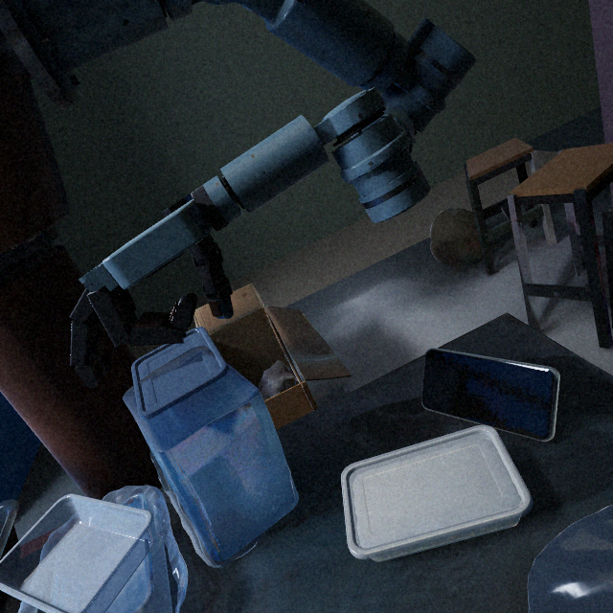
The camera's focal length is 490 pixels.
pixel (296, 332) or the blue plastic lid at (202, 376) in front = blue plastic lid at (202, 376)
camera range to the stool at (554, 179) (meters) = 1.252
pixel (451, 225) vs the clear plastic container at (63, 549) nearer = clear plastic container at (63, 549)
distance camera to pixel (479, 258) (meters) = 2.021
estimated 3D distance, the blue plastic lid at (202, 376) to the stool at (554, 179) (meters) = 1.108
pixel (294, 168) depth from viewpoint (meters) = 0.431
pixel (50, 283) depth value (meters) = 0.568
